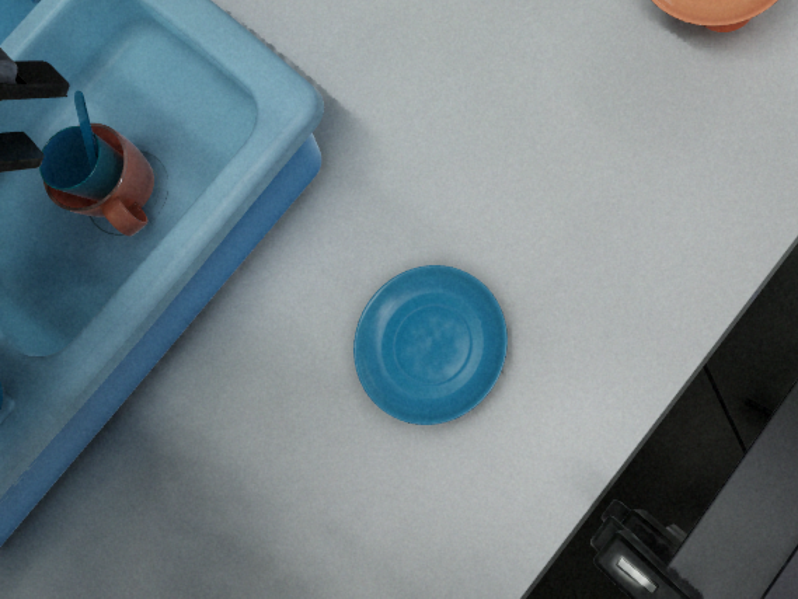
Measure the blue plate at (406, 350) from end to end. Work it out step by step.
True span ≈ 9.9 cm
Edge pixels: (373, 402), (488, 287)
Apparent span = √((488 - 373)² + (402 - 287)²) = 163 px
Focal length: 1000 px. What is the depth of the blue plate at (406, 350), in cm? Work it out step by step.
Depth = focal length × true span / apparent span = 1000 × 9.9 / 163 = 60.7 cm
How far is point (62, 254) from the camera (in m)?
0.653
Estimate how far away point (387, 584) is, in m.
0.592
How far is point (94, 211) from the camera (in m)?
0.616
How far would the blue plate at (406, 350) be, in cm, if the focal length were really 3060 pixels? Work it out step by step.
Depth = focal length × true span / apparent span = 3060 × 9.9 / 163 = 185.9 cm
